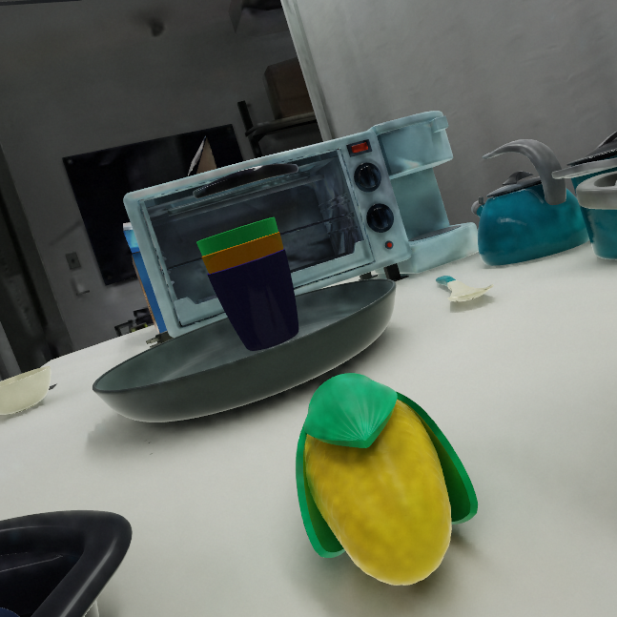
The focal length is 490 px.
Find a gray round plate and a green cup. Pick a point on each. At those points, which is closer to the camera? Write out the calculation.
Gray round plate: pixel (356, 319), depth ≈ 31.5 cm
Green cup: pixel (208, 249), depth ≈ 44.0 cm
Comparison: 31.5 < 44.0
Closer to the camera: gray round plate
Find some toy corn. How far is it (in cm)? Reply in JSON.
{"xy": [418, 483], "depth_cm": 11.9}
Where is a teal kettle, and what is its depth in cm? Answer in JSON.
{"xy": [545, 225], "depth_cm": 49.6}
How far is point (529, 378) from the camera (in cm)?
22.7
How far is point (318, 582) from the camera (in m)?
0.14
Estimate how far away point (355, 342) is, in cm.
32.1
